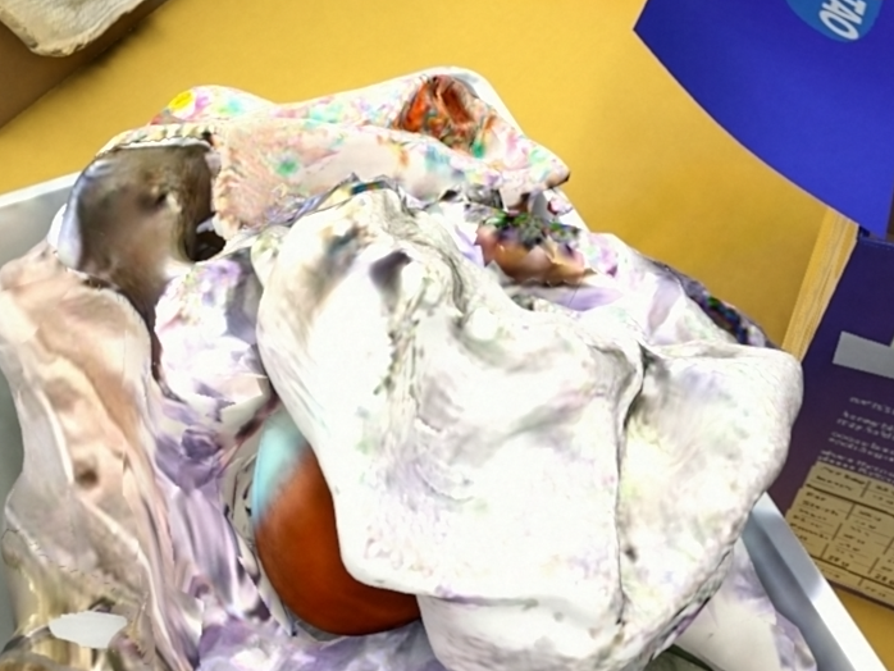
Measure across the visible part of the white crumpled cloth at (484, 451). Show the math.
True size ≈ 15.2 cm
Opposite edges: (256, 333), (726, 577)
Apparent size = √((726 - 256)² + (577 - 333)²) = 530 px
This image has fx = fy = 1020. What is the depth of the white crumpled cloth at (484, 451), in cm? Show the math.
Distance from the camera = focal length · true size / apparent size = 1020 · 15.2 / 530 = 29.3 cm
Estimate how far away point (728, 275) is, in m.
0.59
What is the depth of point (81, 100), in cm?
77.8
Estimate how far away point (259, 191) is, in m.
0.41
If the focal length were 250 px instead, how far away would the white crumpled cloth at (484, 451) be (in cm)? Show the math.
Distance from the camera = focal length · true size / apparent size = 250 · 15.2 / 530 = 7.2 cm
